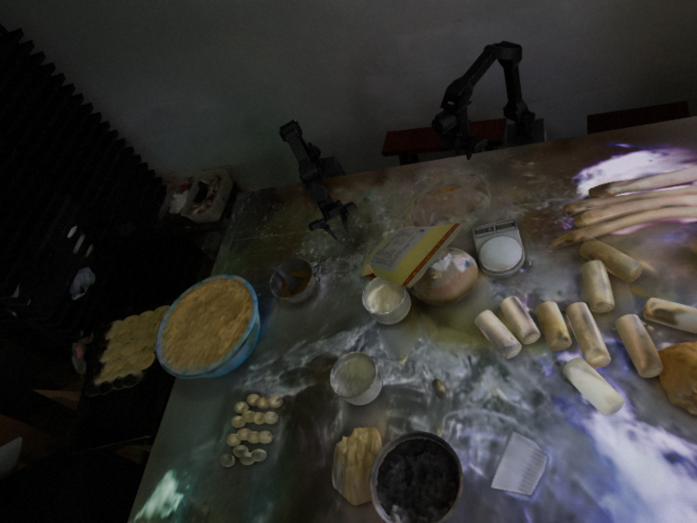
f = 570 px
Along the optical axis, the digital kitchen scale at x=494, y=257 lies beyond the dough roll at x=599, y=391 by 0.40 m.
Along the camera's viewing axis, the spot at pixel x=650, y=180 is 1.83 m out.
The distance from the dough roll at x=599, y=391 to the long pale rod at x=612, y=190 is 0.72 m.
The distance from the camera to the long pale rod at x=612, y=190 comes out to 1.88 m.
